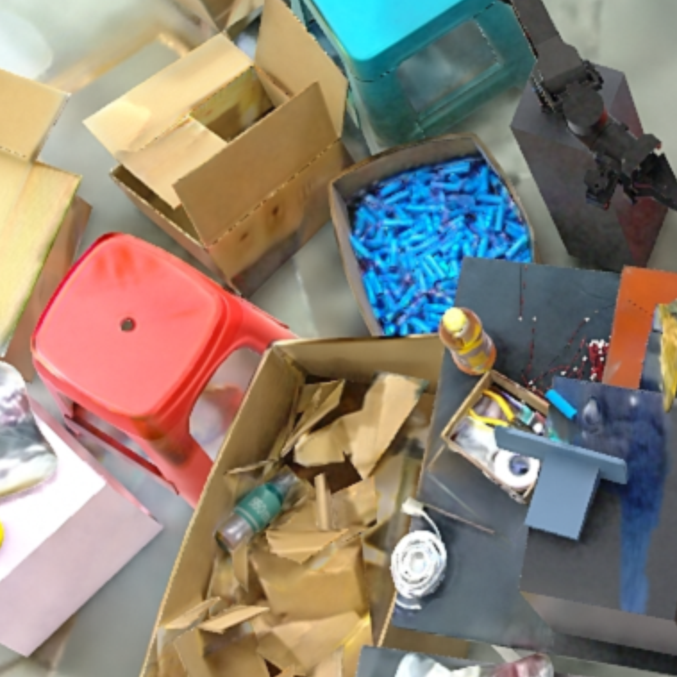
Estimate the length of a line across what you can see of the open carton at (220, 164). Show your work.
Actual size ≈ 44.0 cm
Edge pixels: (152, 221), (339, 66)
Size in the image = √((339 - 152)² + (221 - 66)²) = 243 px
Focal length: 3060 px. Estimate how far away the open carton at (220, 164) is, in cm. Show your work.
Depth = focal length · actual size / size in the image = 3060 · 44.0 / 243 = 554.1 cm
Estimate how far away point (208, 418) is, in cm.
551.3
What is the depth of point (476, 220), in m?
5.31
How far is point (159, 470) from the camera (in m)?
5.35
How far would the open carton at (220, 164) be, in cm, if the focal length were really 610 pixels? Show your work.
Depth = focal length · actual size / size in the image = 610 · 44.0 / 243 = 110.5 cm
